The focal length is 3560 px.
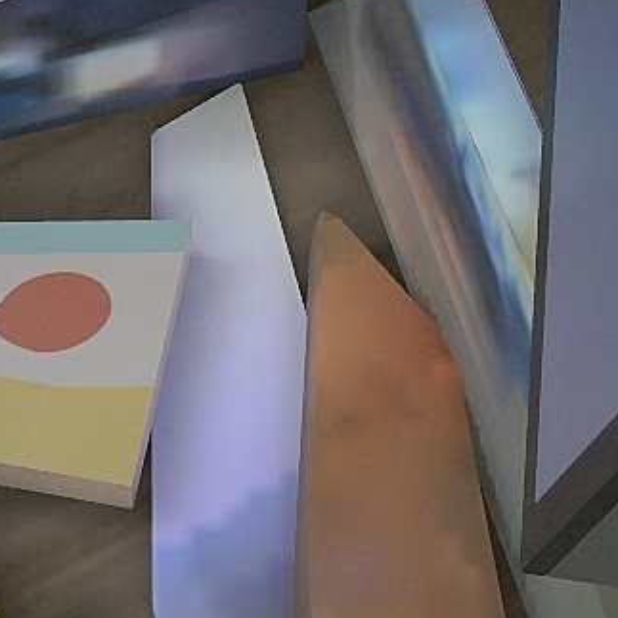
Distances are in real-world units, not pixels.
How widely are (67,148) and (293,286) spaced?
64mm

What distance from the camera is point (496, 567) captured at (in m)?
0.82

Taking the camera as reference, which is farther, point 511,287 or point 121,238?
point 121,238

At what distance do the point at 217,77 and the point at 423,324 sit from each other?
0.271 ft

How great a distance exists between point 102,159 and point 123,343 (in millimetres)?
59

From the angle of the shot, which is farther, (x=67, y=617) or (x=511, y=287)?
(x=67, y=617)

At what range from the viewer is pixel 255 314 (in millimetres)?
833

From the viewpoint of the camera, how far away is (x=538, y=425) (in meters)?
0.68

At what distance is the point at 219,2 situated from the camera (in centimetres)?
80.6

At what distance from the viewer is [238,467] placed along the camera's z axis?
0.82m

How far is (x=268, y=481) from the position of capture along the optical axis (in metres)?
0.82

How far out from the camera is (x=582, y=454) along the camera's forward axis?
2.116 feet

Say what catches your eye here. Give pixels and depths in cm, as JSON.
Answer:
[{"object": "long flat package", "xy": [240, 282], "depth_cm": 83.5}]

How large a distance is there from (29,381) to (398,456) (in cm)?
8.5

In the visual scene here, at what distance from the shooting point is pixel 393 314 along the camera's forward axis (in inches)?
32.08

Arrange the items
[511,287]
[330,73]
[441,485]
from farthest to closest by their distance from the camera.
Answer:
[330,73] > [441,485] > [511,287]

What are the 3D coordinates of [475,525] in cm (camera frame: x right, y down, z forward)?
(3.7, 4.9, 80.0)

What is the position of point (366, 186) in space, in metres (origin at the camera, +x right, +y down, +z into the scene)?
(0.014, -0.029, 0.850)
